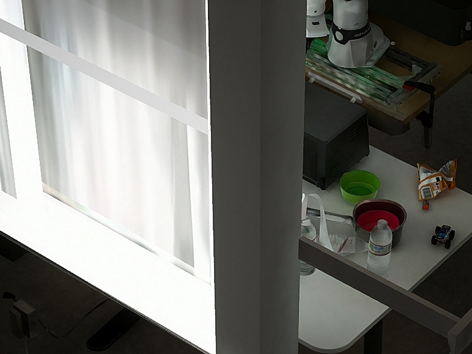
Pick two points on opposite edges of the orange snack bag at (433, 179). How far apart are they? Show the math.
Physical span ≈ 11.0 cm
Opposite edges: (418, 182), (455, 177)
Span in pixels = √((455 − 418)² + (182 − 177)²) = 37 px
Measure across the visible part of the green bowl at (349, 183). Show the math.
Physical span ≈ 12.1 cm
Opposite edges: (341, 191), (378, 179)
Span in pixels = √((378 − 341)² + (191 − 179)²) = 39 px
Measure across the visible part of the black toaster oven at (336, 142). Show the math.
Physical span ≈ 29.4 cm
Opposite edges: (335, 181), (338, 85)
Span in pixels = √((338 − 335)² + (181 − 85)²) = 96 px
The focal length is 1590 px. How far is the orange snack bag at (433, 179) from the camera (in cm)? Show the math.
Depth = focal length × physical span / span in pixels = 1590 × 11.0 / 37 = 472.7 cm
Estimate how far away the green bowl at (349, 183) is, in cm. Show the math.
Depth = focal length × physical span / span in pixels = 1590 × 12.1 / 39 = 493.3 cm
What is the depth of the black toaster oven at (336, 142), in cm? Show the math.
Depth = focal length × physical span / span in pixels = 1590 × 29.4 / 96 = 486.9 cm
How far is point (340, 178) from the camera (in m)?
4.711
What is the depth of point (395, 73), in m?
5.245
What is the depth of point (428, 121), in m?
5.151
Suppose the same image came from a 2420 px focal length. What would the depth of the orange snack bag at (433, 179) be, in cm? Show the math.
Depth = focal length × physical span / span in pixels = 2420 × 11.0 / 37 = 719.5 cm
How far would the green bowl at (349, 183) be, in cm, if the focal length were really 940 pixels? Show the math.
Depth = focal length × physical span / span in pixels = 940 × 12.1 / 39 = 291.6 cm
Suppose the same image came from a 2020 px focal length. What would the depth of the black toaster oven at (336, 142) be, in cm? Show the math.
Depth = focal length × physical span / span in pixels = 2020 × 29.4 / 96 = 618.6 cm
